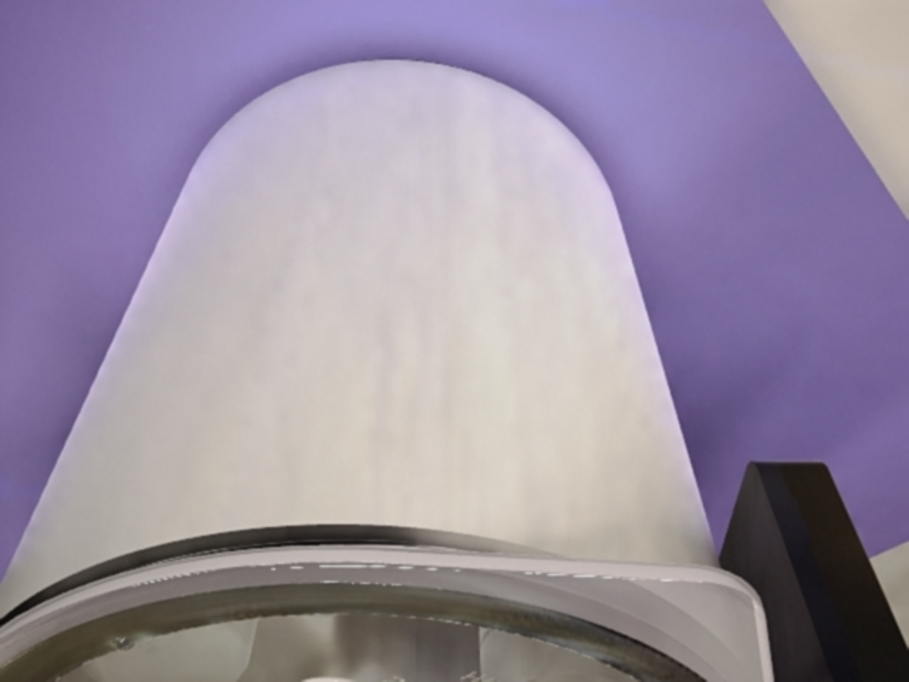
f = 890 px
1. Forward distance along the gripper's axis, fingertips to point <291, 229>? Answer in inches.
approximately 0.5 in
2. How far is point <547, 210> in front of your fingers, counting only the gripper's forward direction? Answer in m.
approximately 0.026 m
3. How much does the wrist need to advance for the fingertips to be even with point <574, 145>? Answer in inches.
approximately 2.3 in
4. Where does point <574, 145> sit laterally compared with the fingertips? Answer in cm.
right: 3.2 cm
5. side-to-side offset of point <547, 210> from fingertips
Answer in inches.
right: 1.0 in
